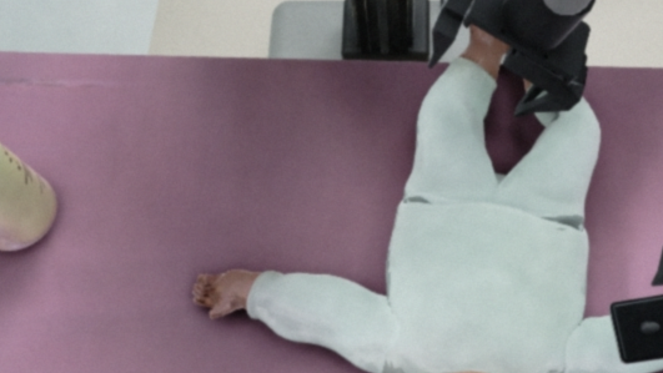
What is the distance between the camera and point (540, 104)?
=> 25.0 inches
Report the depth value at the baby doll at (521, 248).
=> 25.1 inches
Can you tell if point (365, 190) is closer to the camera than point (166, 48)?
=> Yes
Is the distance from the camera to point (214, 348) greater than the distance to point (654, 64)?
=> No
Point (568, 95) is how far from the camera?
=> 23.9 inches
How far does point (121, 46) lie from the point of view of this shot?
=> 61.8 inches
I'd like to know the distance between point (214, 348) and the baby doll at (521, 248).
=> 11.4 inches
